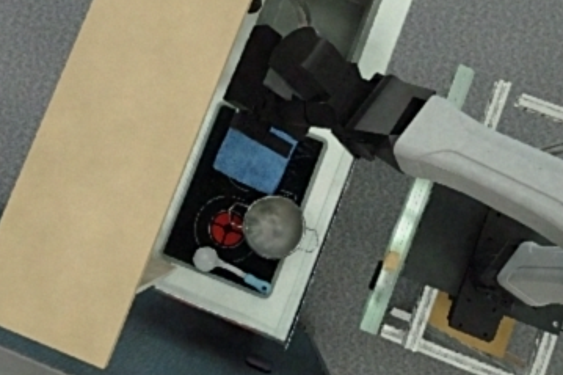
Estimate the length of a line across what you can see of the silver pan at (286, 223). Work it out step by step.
True size ≈ 9.9 cm
Edges: (266, 196), (279, 258)
Size in the image = √((279 - 266)² + (258 - 196)²) = 63 px
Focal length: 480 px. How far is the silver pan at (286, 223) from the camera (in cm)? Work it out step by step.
Depth = focal length × true size / size in the image = 480 × 9.9 / 63 = 75.4 cm
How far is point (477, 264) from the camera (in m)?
0.72
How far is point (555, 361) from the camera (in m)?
1.35
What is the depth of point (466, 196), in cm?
76.3
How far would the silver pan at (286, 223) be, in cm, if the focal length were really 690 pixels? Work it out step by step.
Depth = focal length × true size / size in the image = 690 × 9.9 / 63 = 108.4 cm
